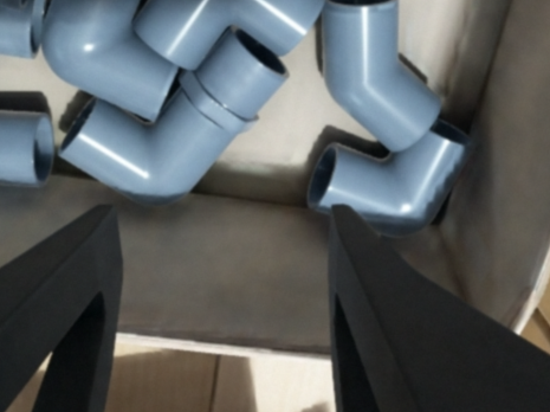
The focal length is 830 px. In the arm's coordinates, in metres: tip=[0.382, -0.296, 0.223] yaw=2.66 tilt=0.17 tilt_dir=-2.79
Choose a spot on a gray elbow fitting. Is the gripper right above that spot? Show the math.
Gray elbow fitting: at (192, 1)
Spot straight below the gripper: (199, 10)
Error right in the image ≈ -0.002 m
Error up in the image ≈ 0.002 m
Image right, in the arm's axes = (cos(yaw), sin(yaw)) = (cos(2.66), sin(2.66)) = (-0.886, 0.463)
Image up, in the arm's axes = (-sin(yaw), cos(yaw)) = (-0.463, -0.886)
Move = error right × image right + error up × image up = -0.002 × (-0.886, 0.463) + 0.002 × (-0.463, -0.886) = (0.001, -0.003) m
New position = tip + move = (0.382, -0.296) + (0.001, -0.003) = (0.383, -0.299) m
Distance to move = √(0.001² + (-0.003)²) = 0.003 m
Lined up (within 0.02 m)? 0.003 < 0.02, so yes
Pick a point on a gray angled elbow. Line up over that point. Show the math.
Gray angled elbow: at (368, 47)
Spot straight below the gripper: (199, 10)
Error right in the image ≈ 0.054 m
Error up in the image ≈ -0.015 m
Image right, in the arm's axes = (cos(yaw), sin(yaw)) = (cos(2.66), sin(2.66)) = (-0.886, 0.463)
Image up, in the arm's axes = (-sin(yaw), cos(yaw)) = (-0.463, -0.886)
Move = error right × image right + error up × image up = 0.054 × (-0.886, 0.463) + (-0.015) × (-0.463, -0.886) = (-0.041, 0.038) m
New position = tip + move = (0.382, -0.296) + (-0.041, 0.038) = (0.341, -0.258) m
Distance to move = √((-0.041)² + 0.038²) = 0.056 m
Already lined up (within 0.02 m)? 0.056 ≥ 0.02, so no
